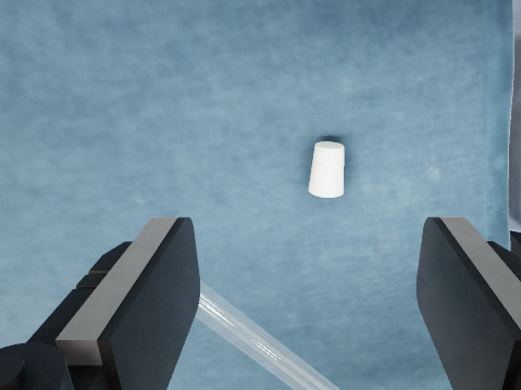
### In the real world, how wide is the white stopper? [cm] Write numbers in words.
two centimetres

### Camera-to-glass test tube range? [cm] Write numbers in words.
twenty-six centimetres

### What's the length of the vector from the glass test tube @ (219, 319) to the white stopper @ (321, 172)? [cm] Write numbers in words.
twelve centimetres

### How far off is the white stopper from whoever took this picture? [cm] Write numbers in words.
twenty-two centimetres

### What length does the white stopper have? [cm] Write numbers in words.
three centimetres

